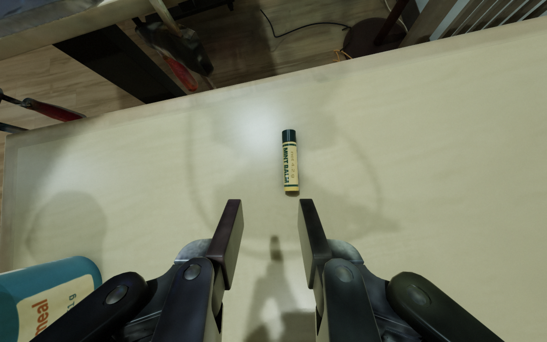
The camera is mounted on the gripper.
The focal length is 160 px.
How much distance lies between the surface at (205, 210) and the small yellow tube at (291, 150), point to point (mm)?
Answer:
I'd say 120 mm.
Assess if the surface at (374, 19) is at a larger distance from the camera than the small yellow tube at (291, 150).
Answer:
Yes.
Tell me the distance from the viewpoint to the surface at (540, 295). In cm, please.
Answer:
The depth is 16 cm.
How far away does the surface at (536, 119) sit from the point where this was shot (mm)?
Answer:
Its depth is about 176 mm.
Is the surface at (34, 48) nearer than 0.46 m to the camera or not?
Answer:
Yes.
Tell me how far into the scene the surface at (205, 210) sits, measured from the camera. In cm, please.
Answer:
About 19 cm from the camera.
